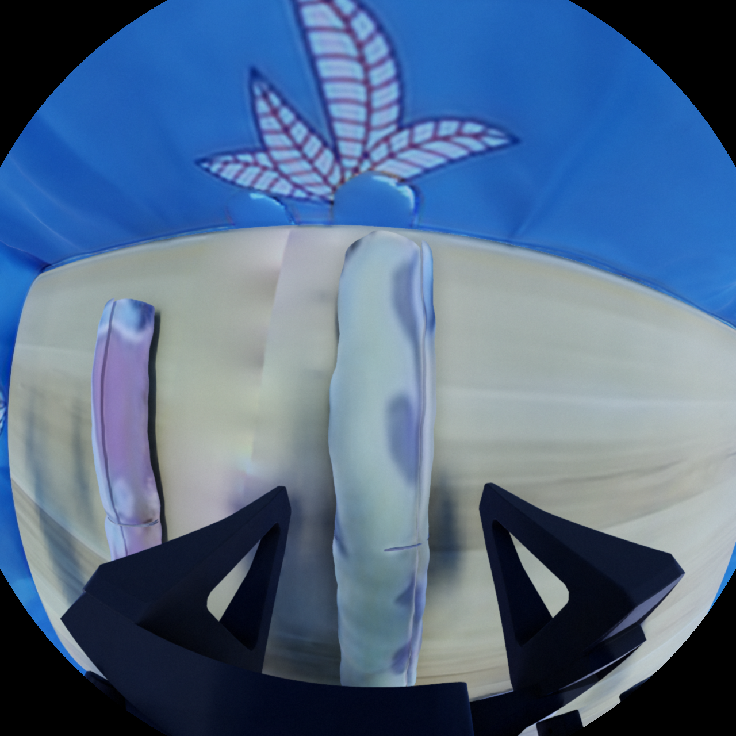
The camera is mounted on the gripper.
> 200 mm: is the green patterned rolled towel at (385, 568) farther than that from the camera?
No
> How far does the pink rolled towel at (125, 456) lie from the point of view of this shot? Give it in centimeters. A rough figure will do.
It's 12 cm away.
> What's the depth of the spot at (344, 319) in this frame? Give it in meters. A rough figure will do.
The spot at (344, 319) sits about 0.12 m away.
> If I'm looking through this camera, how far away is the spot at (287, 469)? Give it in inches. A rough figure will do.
The depth is 6 in.
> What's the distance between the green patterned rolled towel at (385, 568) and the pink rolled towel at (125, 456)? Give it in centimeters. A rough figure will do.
It's about 15 cm.
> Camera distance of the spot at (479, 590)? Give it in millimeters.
It's 128 mm away.
